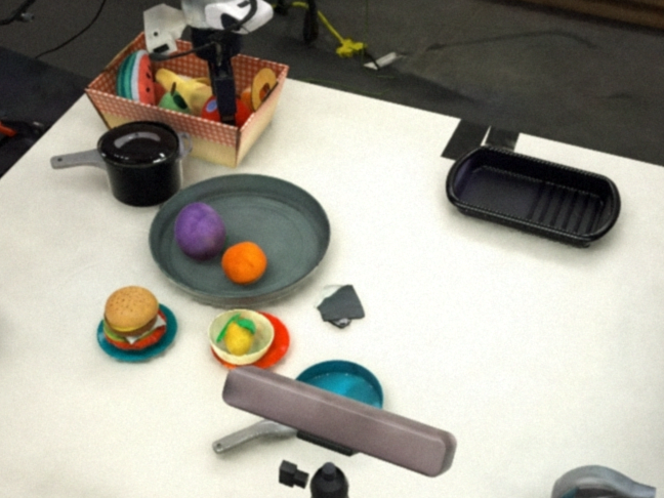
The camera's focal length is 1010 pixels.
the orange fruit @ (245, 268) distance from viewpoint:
4 ft
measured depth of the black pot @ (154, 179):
5 ft
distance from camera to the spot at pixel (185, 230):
4 ft
